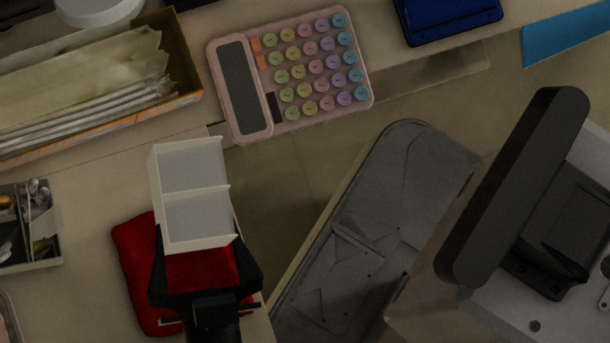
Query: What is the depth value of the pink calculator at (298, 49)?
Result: 2.47 m
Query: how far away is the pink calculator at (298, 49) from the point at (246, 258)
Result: 0.33 m
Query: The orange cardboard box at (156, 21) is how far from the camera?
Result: 2.44 m
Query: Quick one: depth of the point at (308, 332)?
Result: 2.95 m
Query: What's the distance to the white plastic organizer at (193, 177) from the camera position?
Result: 2.23 m
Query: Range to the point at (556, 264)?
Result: 1.68 m
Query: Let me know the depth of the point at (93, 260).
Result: 2.44 m
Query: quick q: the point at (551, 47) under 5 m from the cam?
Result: yes
